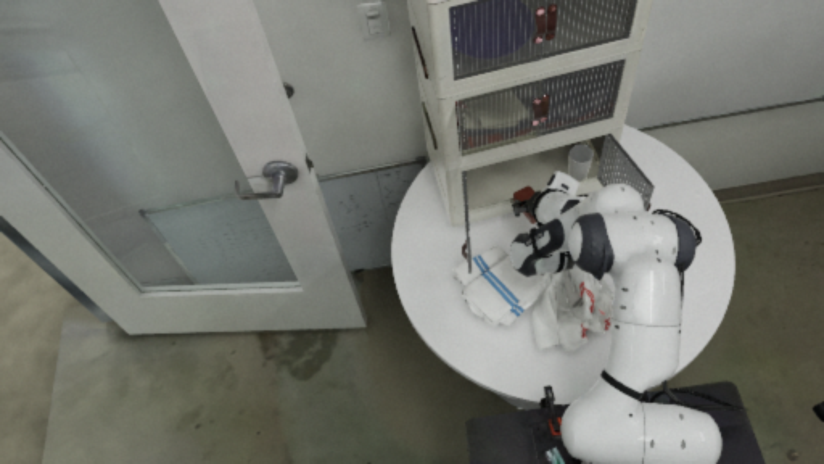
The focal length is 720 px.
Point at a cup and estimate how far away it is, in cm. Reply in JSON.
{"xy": [580, 165], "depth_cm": 196.0}
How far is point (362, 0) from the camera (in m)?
1.78
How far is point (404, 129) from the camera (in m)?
2.21
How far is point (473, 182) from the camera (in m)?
2.08
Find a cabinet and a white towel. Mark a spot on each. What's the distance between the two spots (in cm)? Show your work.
Cabinet: pixel (510, 131), depth ≈ 172.5 cm
White towel: pixel (506, 295), depth ≈ 183.3 cm
Difference in the image plane ≈ 40.4 cm
Depth difference = 183.3 − 172.5 = 10.8 cm
Distance = √(difference in the image plane² + depth difference²) = √(40.4² + 10.8²) = 41.8 cm
